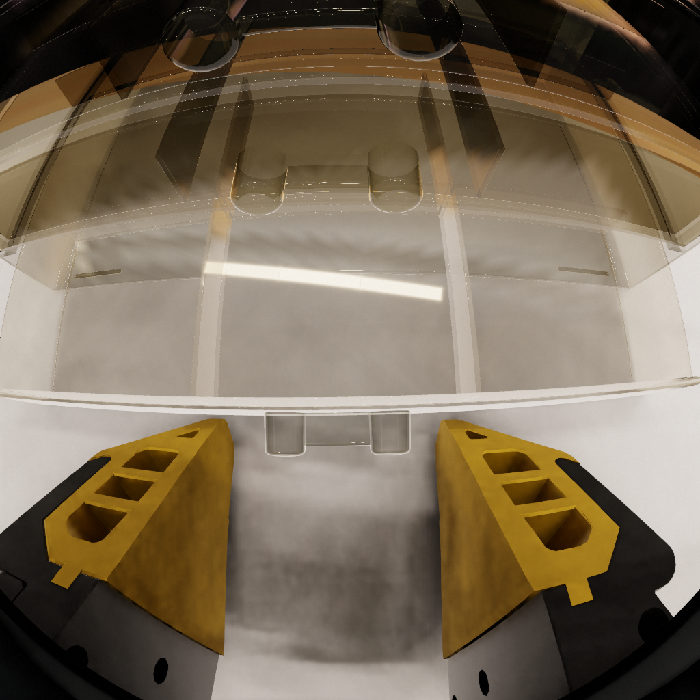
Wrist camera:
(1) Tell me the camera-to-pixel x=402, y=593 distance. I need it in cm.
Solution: Pixel x=402, y=593 sits about 8.9 cm away.
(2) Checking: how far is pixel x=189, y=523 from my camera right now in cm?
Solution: The camera is 6.4 cm from pixel x=189, y=523.
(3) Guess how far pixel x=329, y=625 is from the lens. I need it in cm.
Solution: It's about 8.6 cm away.
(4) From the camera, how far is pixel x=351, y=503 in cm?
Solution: Depth: 9.6 cm.
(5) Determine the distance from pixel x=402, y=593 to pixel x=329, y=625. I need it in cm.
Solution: ~2.4 cm
